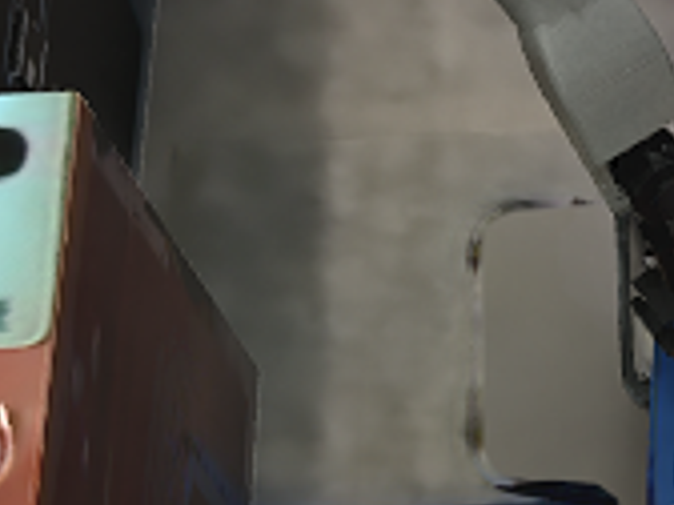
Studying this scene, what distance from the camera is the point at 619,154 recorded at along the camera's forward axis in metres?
1.552

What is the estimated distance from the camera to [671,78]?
1489mm

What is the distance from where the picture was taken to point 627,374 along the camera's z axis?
7.191 feet

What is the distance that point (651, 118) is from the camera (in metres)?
1.500

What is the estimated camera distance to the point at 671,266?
62.60 inches

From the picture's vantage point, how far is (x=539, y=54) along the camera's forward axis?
4.846 feet

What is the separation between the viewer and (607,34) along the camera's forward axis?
1469 millimetres

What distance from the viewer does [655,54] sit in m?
1.479

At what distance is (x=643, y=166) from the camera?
5.004 feet
